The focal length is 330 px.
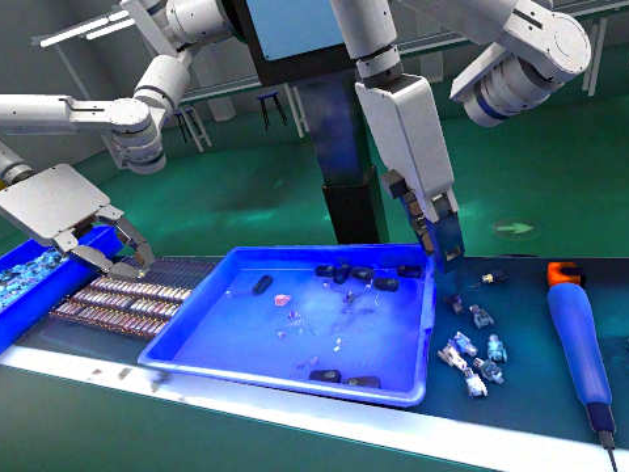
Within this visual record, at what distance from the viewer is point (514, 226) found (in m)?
1.759

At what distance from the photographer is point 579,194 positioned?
1820 millimetres

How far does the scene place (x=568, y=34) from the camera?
391mm

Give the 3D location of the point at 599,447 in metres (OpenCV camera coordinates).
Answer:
(0.284, 0.211, 0.309)

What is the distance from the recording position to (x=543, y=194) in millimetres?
1918

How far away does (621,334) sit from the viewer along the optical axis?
1.287ft

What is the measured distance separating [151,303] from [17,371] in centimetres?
27.1

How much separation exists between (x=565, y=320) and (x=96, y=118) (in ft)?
2.885

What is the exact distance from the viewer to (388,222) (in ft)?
7.023

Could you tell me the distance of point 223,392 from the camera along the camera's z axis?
49.9cm

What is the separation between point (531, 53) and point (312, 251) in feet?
1.515

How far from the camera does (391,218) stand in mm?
2170

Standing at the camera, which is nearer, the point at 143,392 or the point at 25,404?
the point at 143,392

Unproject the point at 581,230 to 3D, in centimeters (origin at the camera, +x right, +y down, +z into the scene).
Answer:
(136.3, -2.9, 159.0)

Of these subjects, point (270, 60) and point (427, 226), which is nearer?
point (427, 226)

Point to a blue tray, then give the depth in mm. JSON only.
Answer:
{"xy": [191, 338], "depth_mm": 612}

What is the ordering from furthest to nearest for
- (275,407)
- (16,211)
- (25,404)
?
(16,211) → (25,404) → (275,407)

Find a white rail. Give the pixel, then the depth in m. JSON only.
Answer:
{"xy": [537, 456], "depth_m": 0.319}

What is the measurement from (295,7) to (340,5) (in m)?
0.461
